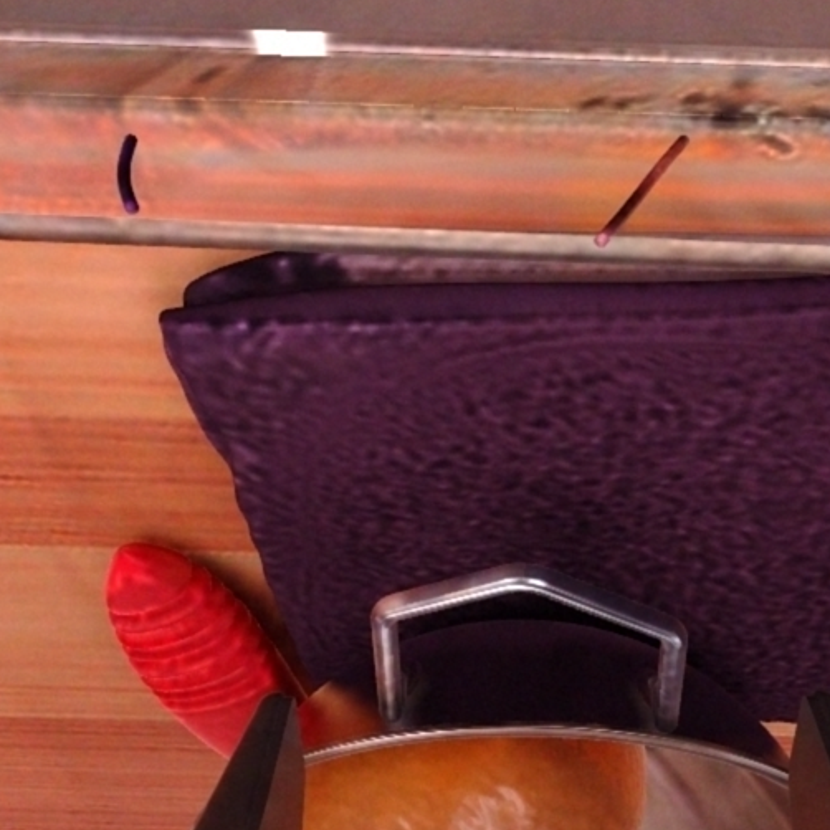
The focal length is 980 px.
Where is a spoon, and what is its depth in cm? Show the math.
Location: (232, 657)
Edges: (140, 679), (242, 602)
Size in the image = √((242 - 140)² + (679 - 602)²) = 128 px
True size ≈ 2.3 cm
Depth = focal length × true size / size in the image = 980 × 2.3 / 128 = 17.6 cm
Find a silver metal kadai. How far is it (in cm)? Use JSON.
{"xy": [728, 819], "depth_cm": 17.6}
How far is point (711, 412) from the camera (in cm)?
11.7
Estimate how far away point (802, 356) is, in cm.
11.1
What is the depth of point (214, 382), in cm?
11.1
